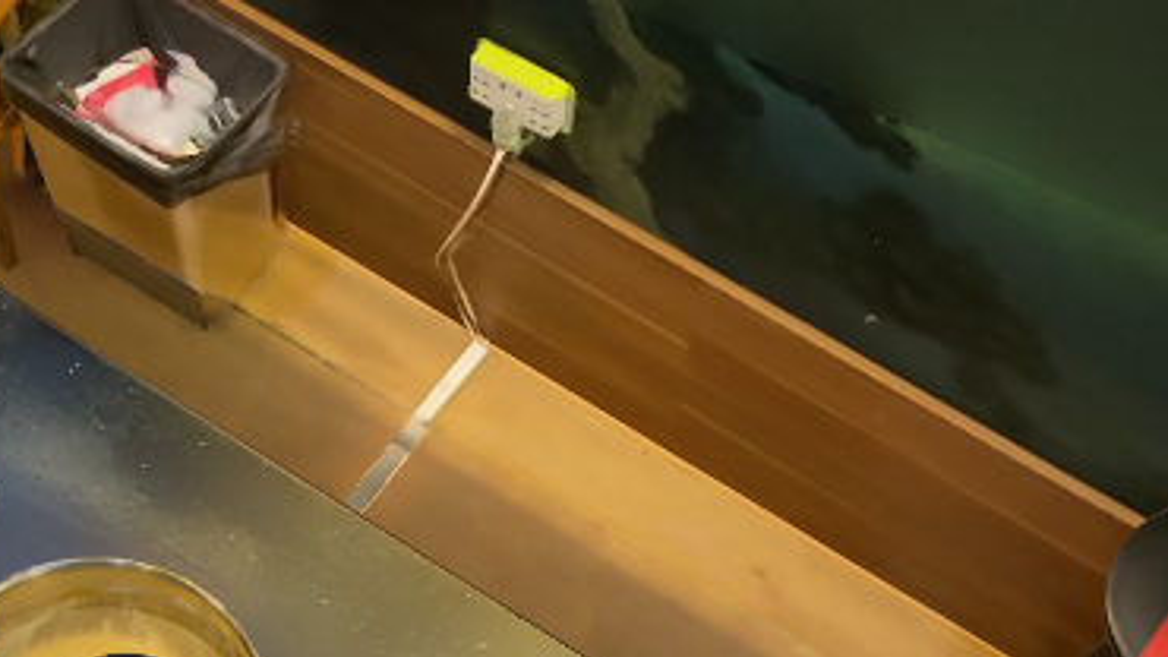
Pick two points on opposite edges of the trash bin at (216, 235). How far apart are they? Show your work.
Actual size ≈ 45.2 cm
Opposite edges: (3, 53), (277, 213)
Size in pixels = √((277 − 3)² + (213 − 53)²) = 317 px
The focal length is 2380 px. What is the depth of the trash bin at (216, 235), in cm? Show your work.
Distance = focal length × actual size ÷ size in pixels = 2380 × 45.2 ÷ 317 = 339.4 cm
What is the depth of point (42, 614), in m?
2.02
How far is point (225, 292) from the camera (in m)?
3.45
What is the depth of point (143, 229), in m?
3.29
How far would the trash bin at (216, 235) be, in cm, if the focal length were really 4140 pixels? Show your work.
Distance = focal length × actual size ÷ size in pixels = 4140 × 45.2 ÷ 317 = 590.3 cm
